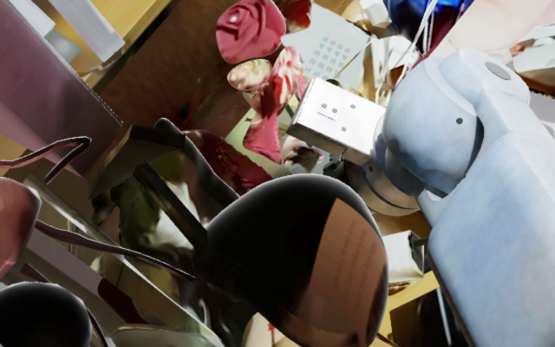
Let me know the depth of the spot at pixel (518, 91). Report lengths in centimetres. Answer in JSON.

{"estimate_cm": 64}

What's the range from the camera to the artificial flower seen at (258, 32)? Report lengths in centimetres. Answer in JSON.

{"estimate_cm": 82}

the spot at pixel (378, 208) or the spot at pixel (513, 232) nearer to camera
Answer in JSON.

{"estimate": "spot at pixel (513, 232)"}

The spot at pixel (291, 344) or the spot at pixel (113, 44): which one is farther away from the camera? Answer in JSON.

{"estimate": "spot at pixel (291, 344)"}

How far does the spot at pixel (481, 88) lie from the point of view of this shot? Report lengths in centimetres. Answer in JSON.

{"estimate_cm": 63}

